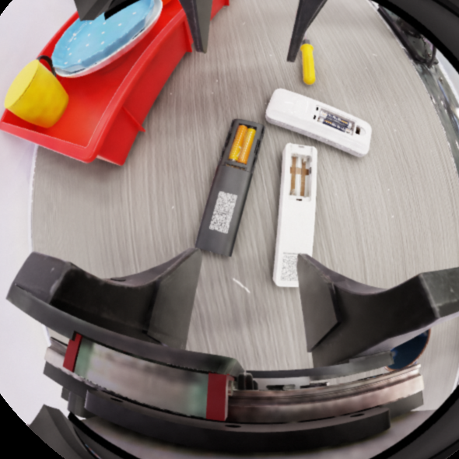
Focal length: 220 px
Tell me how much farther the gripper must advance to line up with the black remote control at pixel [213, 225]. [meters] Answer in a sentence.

In the pointing direction, the distance still to close between the jaws and the black remote control at pixel [213, 225] is 0.058 m.

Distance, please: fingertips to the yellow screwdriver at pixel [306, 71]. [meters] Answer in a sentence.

From the end effector fingertips to the yellow screwdriver at pixel [306, 71] it is 0.245 m.

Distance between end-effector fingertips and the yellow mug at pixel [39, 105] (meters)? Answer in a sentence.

The separation between the fingertips and the yellow mug at pixel [39, 105] measures 0.361 m.

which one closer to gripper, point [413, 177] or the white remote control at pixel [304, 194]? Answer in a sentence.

Of point [413, 177] and the white remote control at pixel [304, 194], the fingers are closer to the white remote control at pixel [304, 194].

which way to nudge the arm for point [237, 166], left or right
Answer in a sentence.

The side of the gripper that point [237, 166] is on is the left.

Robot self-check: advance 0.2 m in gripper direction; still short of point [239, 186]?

No

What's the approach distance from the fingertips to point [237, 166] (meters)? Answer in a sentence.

Counting only the direction the gripper points, point [237, 166] is ahead of the jaw tips by 0.109 m.

